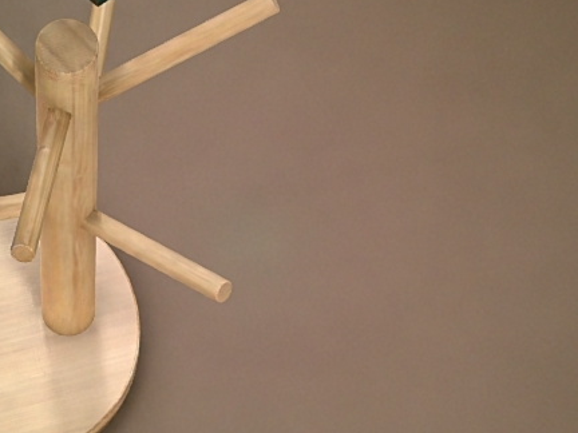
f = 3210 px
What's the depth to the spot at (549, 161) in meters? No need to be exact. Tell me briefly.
About 1.5m.
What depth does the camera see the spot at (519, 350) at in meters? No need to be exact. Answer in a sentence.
I'd estimate 1.5m.
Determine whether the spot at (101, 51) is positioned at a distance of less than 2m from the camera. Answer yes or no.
Yes
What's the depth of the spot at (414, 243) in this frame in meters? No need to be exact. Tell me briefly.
Looks like 1.5m.
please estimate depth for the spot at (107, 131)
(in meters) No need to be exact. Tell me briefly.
Somewhere near 1.5m.
